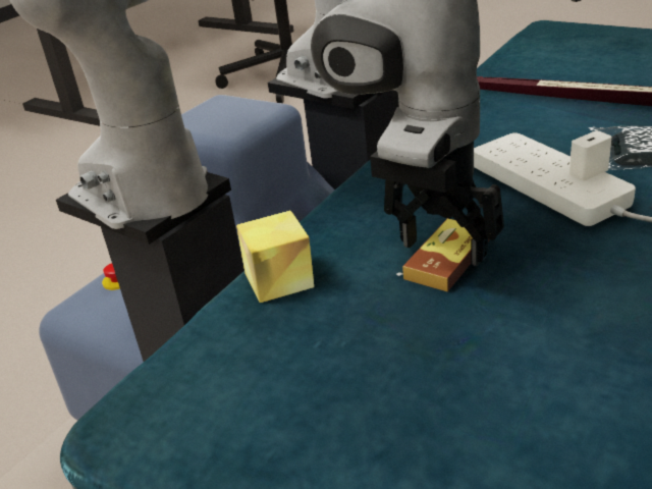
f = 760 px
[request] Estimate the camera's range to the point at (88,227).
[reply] about 2.478 m
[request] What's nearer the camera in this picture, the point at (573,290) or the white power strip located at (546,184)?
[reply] the point at (573,290)
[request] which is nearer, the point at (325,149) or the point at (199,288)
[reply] the point at (199,288)
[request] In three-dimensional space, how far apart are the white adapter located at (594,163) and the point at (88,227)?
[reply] about 1.852 m
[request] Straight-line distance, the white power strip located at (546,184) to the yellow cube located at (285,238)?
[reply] about 0.374 m
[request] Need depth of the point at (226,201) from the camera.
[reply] about 1.152 m
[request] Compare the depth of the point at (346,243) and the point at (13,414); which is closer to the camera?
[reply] the point at (346,243)
